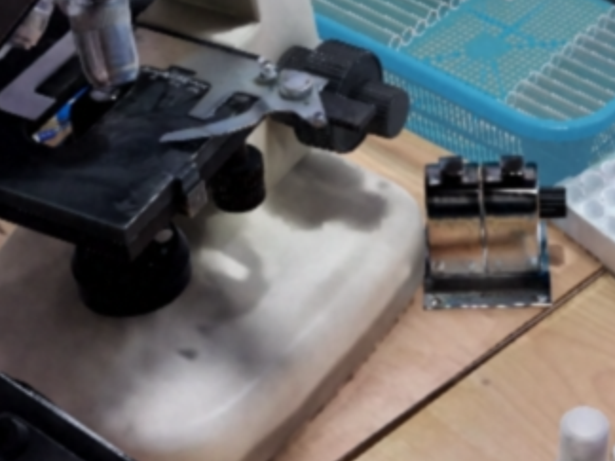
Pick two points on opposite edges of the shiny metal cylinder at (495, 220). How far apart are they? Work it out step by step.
Real size ≈ 7.7 cm
Endpoints: (495, 161), (495, 308)
Size in the image = 308 - 161 = 147 px
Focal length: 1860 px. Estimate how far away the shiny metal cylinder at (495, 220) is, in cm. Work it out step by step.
Depth = focal length × real size / size in the image = 1860 × 7.7 / 147 = 97.4 cm
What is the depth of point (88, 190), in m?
0.775
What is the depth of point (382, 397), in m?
0.923
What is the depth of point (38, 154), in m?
0.795
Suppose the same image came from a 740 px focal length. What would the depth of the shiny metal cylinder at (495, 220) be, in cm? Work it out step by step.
Depth = focal length × real size / size in the image = 740 × 7.7 / 147 = 38.8 cm
